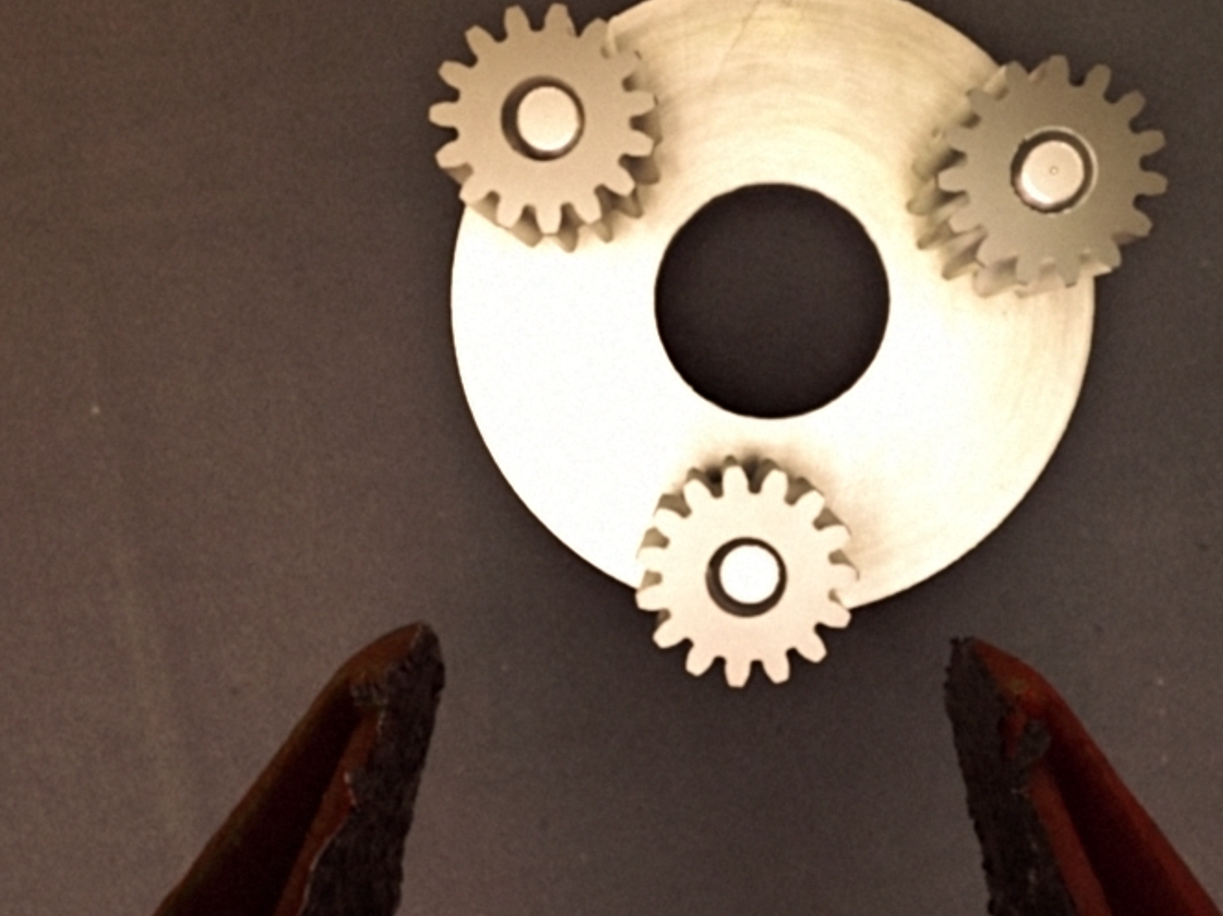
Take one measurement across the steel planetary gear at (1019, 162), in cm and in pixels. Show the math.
Real size ≈ 4.2 cm
Opposite edges: (958, 101), (1120, 263)
Size in pixels = √((1120 - 958)² + (263 - 101)²) = 229 px
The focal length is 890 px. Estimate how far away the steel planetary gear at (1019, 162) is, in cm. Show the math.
Depth = focal length × real size / size in pixels = 890 × 4.2 / 229 = 16.3 cm
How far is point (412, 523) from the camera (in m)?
0.203
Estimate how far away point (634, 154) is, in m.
0.163
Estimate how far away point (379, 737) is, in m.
0.084
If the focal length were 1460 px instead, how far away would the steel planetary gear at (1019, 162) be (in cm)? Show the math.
Depth = focal length × real size / size in pixels = 1460 × 4.2 / 229 = 26.8 cm
